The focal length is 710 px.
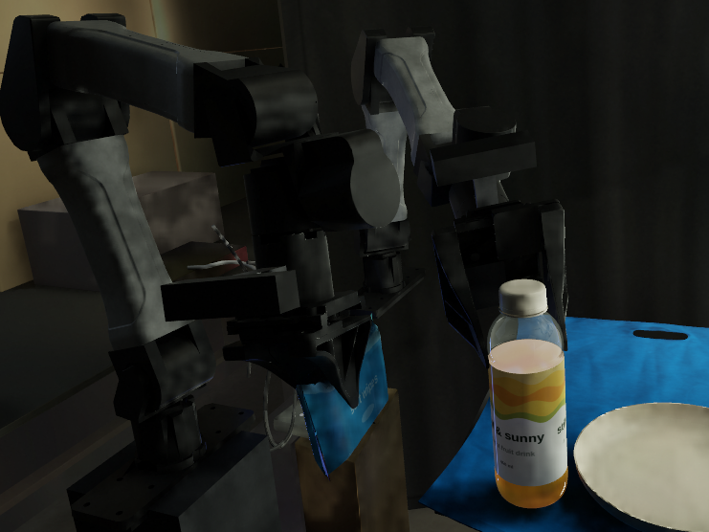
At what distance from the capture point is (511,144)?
60.2cm

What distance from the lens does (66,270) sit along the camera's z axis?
1.50 meters

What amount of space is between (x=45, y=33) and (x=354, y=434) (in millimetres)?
428

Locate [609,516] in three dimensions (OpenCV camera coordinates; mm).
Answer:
(222, 219, 608)

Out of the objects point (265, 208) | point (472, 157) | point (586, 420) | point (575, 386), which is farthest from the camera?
point (575, 386)

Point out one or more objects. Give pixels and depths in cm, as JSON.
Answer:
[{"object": "blue packet", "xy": [341, 427], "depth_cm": 59.5}, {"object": "orange drink bottle", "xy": [518, 424], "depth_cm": 58.8}]

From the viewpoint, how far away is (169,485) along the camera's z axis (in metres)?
0.74

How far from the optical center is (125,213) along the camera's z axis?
2.312ft

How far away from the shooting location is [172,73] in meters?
0.56

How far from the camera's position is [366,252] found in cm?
115.1

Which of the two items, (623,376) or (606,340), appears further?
(606,340)

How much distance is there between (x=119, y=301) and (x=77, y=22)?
253mm

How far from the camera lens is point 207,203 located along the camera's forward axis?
5.601 ft

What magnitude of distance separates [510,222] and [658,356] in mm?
387

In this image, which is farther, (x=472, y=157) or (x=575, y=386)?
(x=575, y=386)

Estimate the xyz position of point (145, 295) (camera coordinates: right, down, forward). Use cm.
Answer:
(-19.3, 2.6, 70.6)

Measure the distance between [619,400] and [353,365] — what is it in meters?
0.35

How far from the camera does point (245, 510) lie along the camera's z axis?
0.79 m
